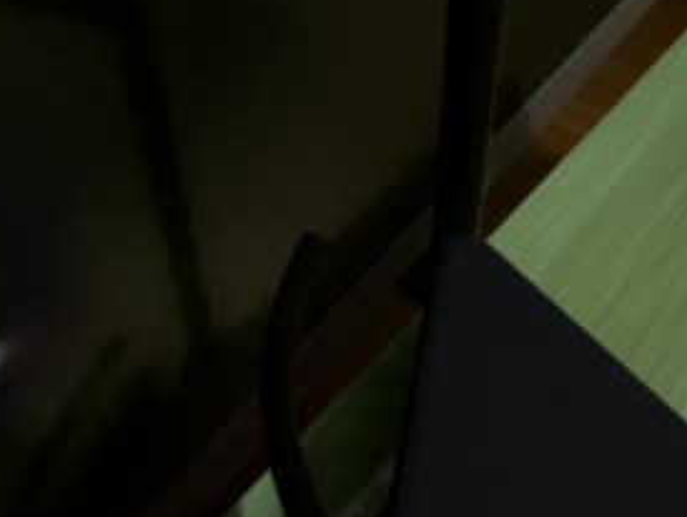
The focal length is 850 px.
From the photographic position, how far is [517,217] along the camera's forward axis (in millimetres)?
615

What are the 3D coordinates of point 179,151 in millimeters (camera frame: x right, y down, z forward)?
(-169, -110, 862)

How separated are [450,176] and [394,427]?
157 mm

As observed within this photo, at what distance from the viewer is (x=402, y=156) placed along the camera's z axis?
1324 mm

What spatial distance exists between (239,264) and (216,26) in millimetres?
338

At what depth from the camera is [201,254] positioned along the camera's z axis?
983 mm

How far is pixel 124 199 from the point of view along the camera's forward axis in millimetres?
825

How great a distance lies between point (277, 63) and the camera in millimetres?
935

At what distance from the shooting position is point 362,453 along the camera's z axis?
1.640 ft

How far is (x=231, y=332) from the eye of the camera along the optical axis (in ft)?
3.690

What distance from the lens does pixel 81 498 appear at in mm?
1004

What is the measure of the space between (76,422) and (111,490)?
162mm

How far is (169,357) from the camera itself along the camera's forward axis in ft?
3.362

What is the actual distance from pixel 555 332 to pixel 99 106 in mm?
473

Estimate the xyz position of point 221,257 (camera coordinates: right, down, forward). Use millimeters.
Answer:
(-147, -2, 1021)

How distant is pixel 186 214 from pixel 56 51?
0.286m

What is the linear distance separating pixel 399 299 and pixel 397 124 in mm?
357

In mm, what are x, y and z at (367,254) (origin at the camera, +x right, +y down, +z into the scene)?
(37, -7, 1379)
